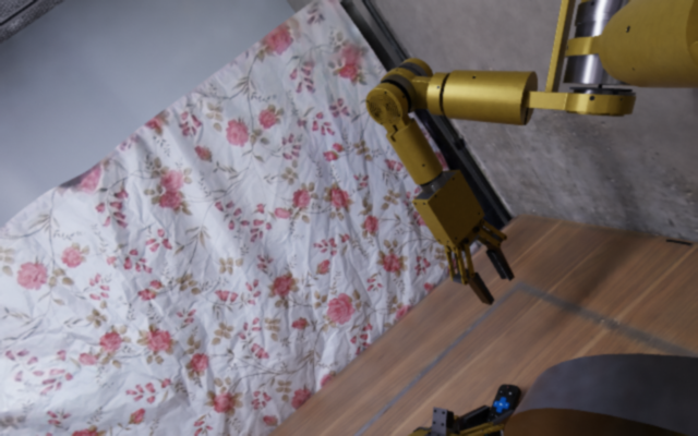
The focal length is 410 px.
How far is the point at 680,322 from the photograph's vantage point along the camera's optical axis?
0.658 metres

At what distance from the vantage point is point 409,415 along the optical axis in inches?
34.21

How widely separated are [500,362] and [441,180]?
431 millimetres

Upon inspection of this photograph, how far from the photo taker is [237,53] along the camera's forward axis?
5.861 feet

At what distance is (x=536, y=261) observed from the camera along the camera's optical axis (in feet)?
3.347

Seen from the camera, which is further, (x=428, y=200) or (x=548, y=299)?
(x=548, y=299)

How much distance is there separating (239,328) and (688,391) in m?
1.117

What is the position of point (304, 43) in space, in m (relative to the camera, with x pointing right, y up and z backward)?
(-0.116, 0.462, -1.086)

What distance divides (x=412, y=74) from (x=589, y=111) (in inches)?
9.65

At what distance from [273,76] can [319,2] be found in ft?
0.768

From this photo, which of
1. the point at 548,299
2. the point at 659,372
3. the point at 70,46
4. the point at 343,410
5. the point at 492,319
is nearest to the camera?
the point at 659,372

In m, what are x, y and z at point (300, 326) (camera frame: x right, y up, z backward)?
(-0.135, -0.302, -1.145)

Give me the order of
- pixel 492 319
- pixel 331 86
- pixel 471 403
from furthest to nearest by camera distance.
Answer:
pixel 331 86
pixel 492 319
pixel 471 403

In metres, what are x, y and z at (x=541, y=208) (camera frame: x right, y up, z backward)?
(0.540, 0.026, -1.155)

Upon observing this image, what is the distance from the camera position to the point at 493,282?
1.059 meters

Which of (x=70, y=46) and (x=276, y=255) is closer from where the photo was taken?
(x=276, y=255)

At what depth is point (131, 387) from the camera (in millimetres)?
1011

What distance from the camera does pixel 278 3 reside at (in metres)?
1.810

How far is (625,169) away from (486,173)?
0.515m

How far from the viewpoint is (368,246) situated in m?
1.175

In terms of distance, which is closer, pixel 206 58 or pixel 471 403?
pixel 471 403

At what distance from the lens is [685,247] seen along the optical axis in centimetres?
76.7

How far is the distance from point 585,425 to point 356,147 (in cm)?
108.6
